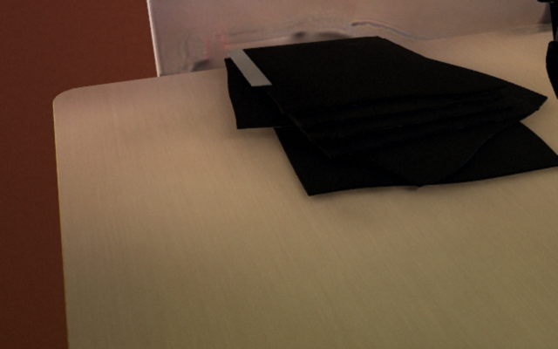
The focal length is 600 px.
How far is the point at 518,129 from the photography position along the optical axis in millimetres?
730

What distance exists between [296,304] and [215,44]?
1.661 feet

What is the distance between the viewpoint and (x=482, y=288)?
52.1 centimetres

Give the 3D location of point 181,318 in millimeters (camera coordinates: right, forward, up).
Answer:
(-80, 496, -119)

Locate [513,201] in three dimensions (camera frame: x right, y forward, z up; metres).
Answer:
(0.243, 0.623, -0.029)

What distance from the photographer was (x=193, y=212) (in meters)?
0.61

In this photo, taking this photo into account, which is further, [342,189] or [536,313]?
[342,189]

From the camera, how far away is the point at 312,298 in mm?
513

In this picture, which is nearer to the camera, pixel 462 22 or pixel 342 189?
pixel 342 189

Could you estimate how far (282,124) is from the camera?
2.313 feet

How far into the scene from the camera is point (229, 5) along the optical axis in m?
0.87

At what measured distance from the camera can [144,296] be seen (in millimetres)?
516

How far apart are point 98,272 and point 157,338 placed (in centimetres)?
10.0

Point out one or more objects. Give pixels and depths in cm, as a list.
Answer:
- black towel [374,73]: 75.8 cm

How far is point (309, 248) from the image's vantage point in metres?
0.57

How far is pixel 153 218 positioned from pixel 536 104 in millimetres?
501

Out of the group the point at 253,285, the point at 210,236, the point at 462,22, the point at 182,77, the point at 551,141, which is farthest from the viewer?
the point at 462,22

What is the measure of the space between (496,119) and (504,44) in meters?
0.29
